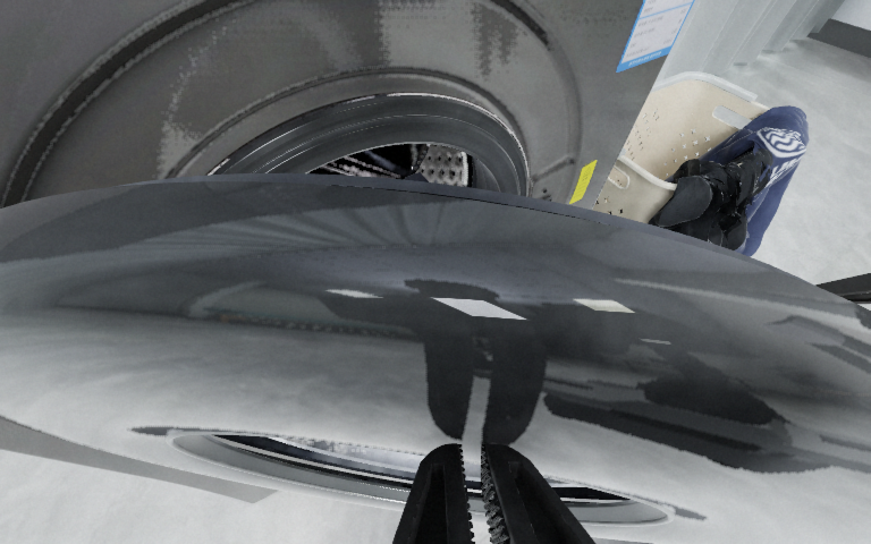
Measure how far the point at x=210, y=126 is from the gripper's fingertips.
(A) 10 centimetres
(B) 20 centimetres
(B)
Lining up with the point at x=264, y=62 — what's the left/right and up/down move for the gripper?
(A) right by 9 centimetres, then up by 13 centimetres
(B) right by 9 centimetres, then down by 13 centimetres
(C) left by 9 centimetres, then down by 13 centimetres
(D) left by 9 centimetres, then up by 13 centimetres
(D)
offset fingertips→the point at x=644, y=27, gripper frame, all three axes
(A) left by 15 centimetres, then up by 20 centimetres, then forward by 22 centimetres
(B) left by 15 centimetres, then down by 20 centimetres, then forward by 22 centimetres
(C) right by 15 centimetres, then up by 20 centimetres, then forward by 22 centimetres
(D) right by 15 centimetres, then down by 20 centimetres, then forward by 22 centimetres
(C)
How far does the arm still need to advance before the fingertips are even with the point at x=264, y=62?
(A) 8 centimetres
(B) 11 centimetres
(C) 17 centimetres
(B)
